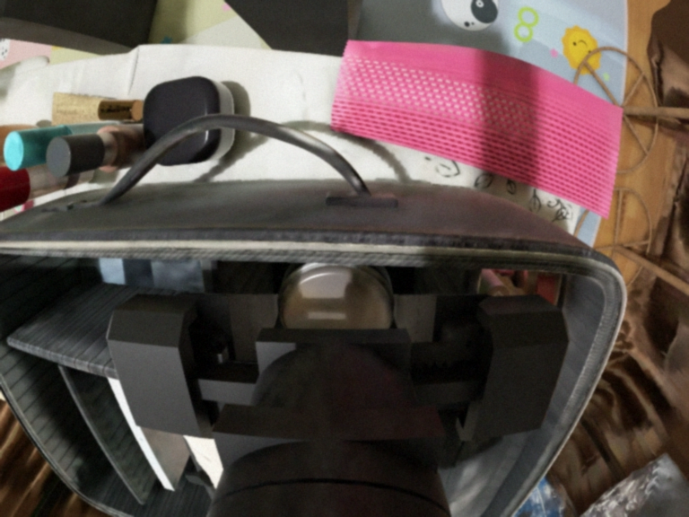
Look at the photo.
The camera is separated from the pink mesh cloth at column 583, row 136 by 24.1 cm.
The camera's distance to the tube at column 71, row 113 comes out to 23.6 cm.
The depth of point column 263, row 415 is 6.7 cm.
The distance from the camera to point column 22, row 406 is 20.0 cm.
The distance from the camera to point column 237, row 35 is 56.5 cm.
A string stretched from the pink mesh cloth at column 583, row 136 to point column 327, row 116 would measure 23.2 cm.
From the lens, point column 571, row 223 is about 28.5 cm away.
